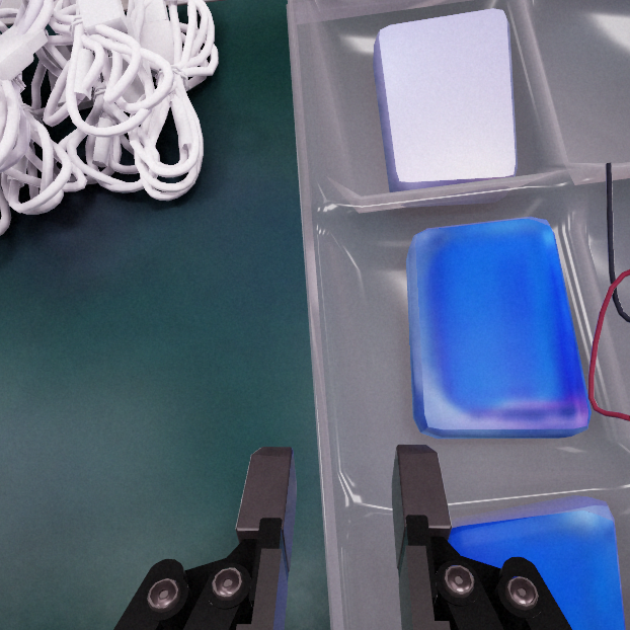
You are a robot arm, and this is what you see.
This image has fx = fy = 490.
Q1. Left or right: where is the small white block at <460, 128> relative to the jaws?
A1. right

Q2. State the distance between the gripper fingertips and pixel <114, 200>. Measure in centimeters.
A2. 15.5

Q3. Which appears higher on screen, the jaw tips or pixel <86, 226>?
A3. pixel <86, 226>

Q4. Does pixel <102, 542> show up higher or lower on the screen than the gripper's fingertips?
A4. lower

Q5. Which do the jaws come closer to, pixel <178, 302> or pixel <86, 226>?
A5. pixel <178, 302>

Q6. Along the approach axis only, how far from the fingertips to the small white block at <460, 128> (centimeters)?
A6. 12.1

